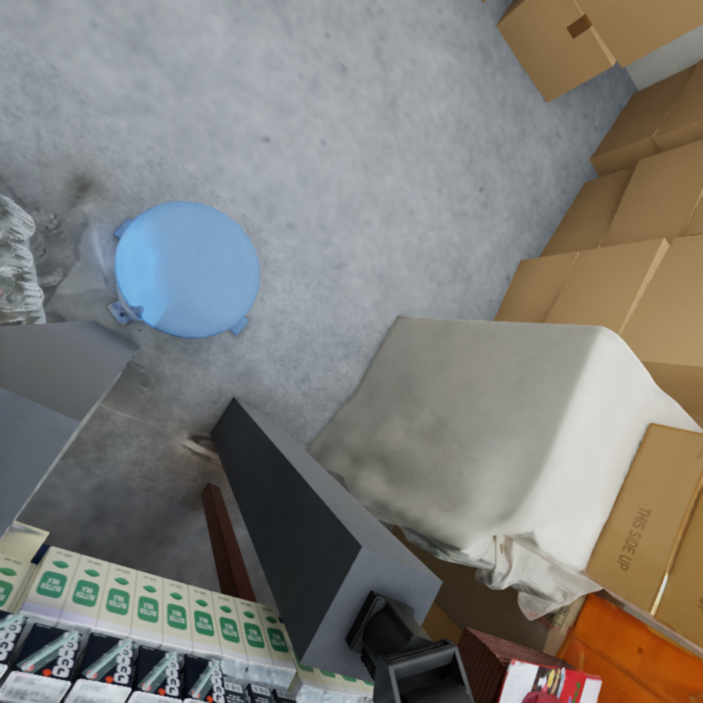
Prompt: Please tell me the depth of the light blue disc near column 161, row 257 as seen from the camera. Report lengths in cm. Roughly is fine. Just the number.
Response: 93

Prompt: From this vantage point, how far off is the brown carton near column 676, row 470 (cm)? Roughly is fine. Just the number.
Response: 87

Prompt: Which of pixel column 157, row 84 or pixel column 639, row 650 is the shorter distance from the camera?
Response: pixel column 639, row 650

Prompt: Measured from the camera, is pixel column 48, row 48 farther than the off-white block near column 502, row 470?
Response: Yes

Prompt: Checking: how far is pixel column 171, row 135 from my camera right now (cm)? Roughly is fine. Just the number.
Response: 119

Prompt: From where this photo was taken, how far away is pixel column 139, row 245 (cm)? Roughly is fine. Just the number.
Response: 91

